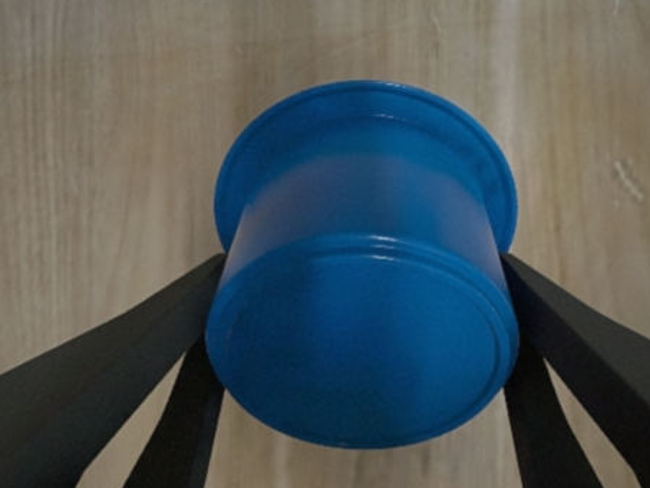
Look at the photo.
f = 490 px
In this photo, of the blue container at pixel (378, 224) and point (408, 135), the one closer to the camera is the blue container at pixel (378, 224).
In this photo, of point (642, 414) and point (254, 310), the one closer to the camera is point (642, 414).
In this photo, of point (335, 157) and point (208, 228), the one closer to the camera is point (335, 157).
In this photo, of point (600, 149) and point (243, 309), the one closer to the camera is point (243, 309).
